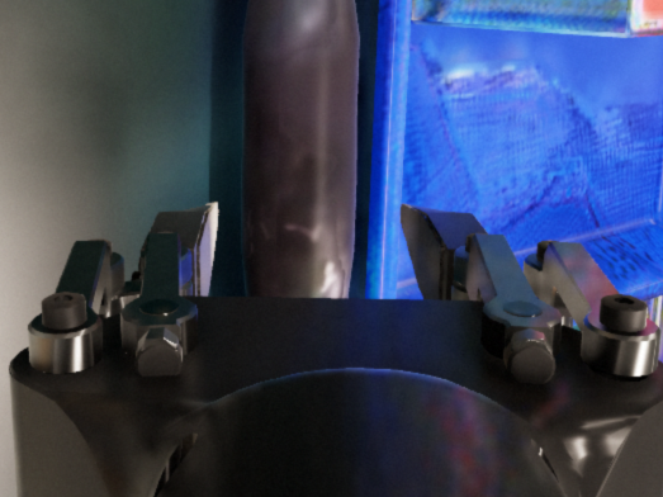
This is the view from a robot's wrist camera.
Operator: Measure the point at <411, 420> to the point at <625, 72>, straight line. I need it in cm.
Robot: about 37 cm
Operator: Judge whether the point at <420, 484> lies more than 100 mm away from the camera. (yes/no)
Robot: no
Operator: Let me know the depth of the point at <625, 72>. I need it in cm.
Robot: about 41 cm
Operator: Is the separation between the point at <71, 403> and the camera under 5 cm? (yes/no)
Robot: no
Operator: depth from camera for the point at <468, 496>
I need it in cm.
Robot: about 7 cm
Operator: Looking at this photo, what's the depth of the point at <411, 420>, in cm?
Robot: about 8 cm
